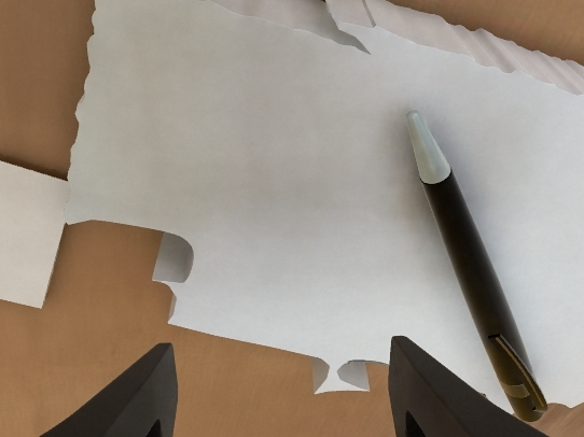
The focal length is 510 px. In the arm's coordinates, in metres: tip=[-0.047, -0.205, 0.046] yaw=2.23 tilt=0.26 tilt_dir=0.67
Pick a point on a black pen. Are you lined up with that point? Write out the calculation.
Black pen: at (503, 333)
Where the gripper would land: (280, 223)
Gap right in the image ~ 0.069 m
Gap up in the image ~ -0.038 m
Image right, in the arm's axes = (cos(yaw), sin(yaw)) = (cos(2.23), sin(2.23)) = (-0.612, 0.790)
Image up, in the arm's axes = (-sin(yaw), cos(yaw)) = (-0.790, -0.612)
Move = gap right * image right + gap up * image up = 0.069 * (-0.612, 0.790) + (-0.038) * (-0.790, -0.612) = (-0.012, 0.078) m
Goal = tip + move = (-0.047, -0.205) + (-0.012, 0.078) = (-0.059, -0.127) m
Distance to move = sqrt((-0.012)**2 + 0.078**2) = 0.079 m
Lined up (within 0.02 m)? 0.079 >= 0.02, so no
